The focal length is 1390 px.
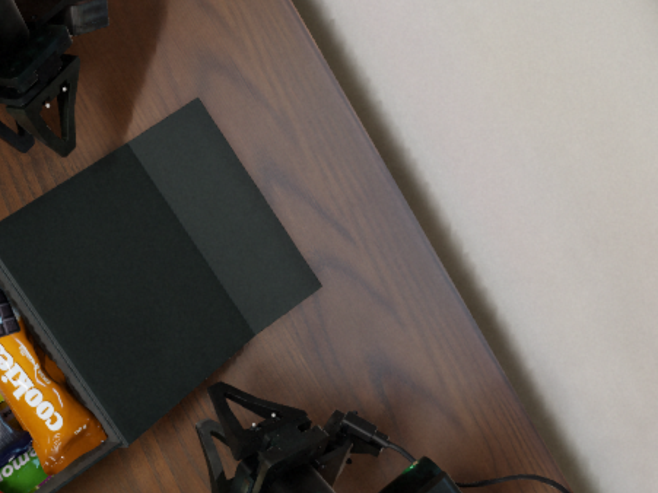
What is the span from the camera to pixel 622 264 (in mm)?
1174

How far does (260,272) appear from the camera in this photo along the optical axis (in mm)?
1229

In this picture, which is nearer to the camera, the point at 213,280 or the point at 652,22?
the point at 652,22

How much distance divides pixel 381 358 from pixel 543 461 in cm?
19.2

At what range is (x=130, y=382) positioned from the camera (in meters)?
1.111

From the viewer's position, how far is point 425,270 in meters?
1.291

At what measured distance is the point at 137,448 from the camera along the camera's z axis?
1.174 m

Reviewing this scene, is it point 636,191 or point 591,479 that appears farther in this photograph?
point 591,479

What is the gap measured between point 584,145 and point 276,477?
1.192 feet

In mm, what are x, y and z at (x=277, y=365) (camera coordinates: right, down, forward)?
(-45, 105, 1228)

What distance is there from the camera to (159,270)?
3.847 ft

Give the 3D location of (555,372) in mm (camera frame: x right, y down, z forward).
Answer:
(222, 124, 1369)

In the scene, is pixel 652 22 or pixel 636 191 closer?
pixel 652 22

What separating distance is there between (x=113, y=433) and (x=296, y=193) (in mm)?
291

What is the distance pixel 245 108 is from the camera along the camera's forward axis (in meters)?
1.244

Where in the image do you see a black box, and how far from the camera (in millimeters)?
(186, 263), 1195 millimeters

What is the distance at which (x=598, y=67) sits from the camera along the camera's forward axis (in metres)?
1.063

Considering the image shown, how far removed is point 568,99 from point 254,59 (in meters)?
0.295
